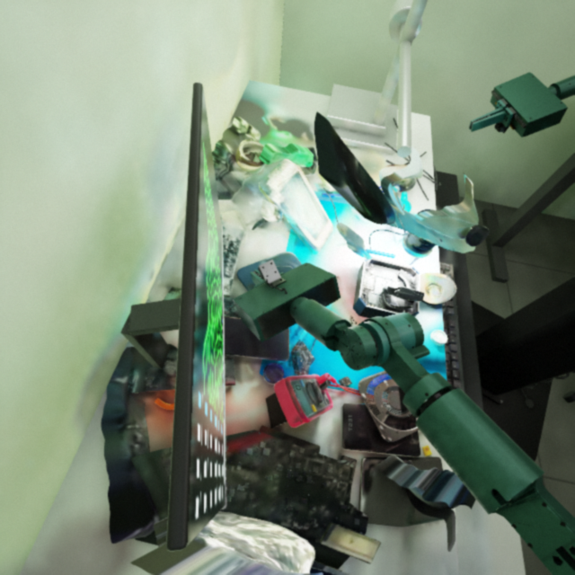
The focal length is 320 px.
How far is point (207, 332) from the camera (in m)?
0.314
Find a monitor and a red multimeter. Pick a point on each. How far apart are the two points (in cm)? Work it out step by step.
Monitor: at (204, 452), depth ≈ 25.7 cm
Red multimeter: at (313, 400), depth ≈ 51.1 cm
Offset across the image ≈ 11.7 cm
Depth offset = 51.1 − 25.7 = 25.4 cm
Total distance = √(offset across the image² + depth offset²) = √(11.7² + 25.4²) = 28.0 cm
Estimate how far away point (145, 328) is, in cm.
42.1
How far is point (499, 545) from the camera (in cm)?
57.2
